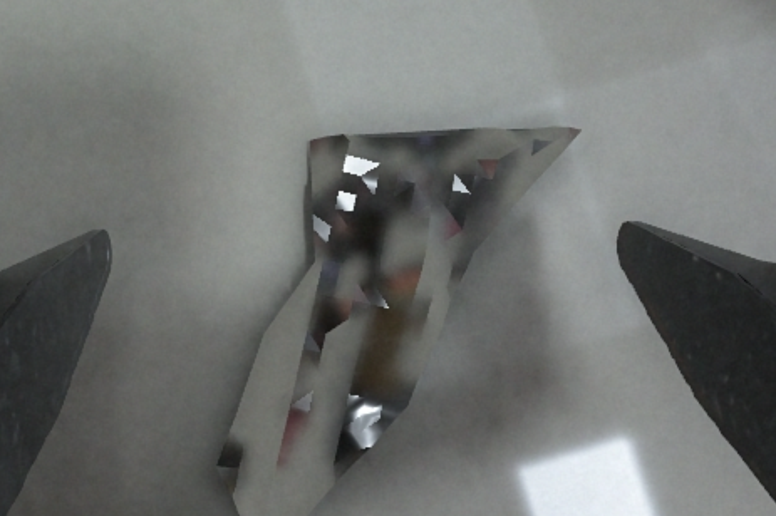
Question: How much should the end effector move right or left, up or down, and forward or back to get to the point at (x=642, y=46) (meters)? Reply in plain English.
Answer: 0.062 meters to the right, 0.026 meters up and 0.036 meters forward in the gripper frame.

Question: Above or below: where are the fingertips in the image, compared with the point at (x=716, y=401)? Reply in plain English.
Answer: The fingertips appear above the point at (x=716, y=401) in the image.

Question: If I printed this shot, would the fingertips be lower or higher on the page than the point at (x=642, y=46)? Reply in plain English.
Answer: In the shot, the fingertips appear lower than the point at (x=642, y=46).

